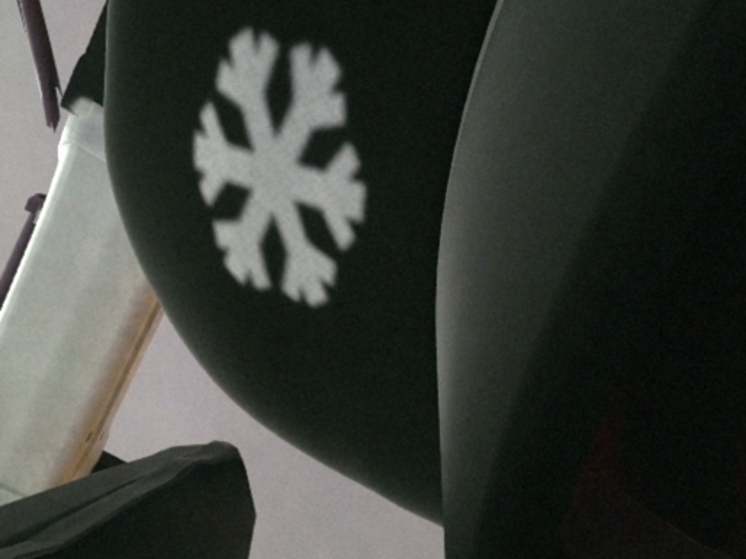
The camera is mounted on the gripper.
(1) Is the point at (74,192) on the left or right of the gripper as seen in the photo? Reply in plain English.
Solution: Horizontally, the point at (74,192) is offset from the gripper to the left.
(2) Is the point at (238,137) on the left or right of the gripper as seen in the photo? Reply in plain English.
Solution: Horizontally, the point at (238,137) is offset from the gripper to the left.
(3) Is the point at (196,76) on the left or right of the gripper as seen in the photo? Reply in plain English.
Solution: Horizontally, the point at (196,76) is offset from the gripper to the left.
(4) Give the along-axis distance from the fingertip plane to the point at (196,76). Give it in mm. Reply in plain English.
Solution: The axial distance from the jaws to the point at (196,76) is 57 mm.
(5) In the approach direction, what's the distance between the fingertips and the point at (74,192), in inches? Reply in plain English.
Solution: Looking down the gripper's axis, the fingertips are behind the point at (74,192) by 9.7 in.
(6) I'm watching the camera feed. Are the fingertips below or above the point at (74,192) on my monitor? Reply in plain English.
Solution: The fingertips appear below the point at (74,192) in the picture.
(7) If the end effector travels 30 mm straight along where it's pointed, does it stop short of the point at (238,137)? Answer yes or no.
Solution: Yes
